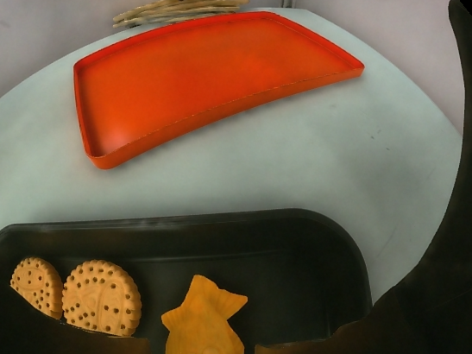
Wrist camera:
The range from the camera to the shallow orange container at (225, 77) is 7.3 inches.
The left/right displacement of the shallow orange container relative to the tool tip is 0.6 inches to the right.
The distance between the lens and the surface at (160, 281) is 4.3 inches.
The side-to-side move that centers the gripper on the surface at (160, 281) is 0.9 inches to the left.
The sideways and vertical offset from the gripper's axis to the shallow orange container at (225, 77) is 0.6 inches to the right and 7.0 inches up.
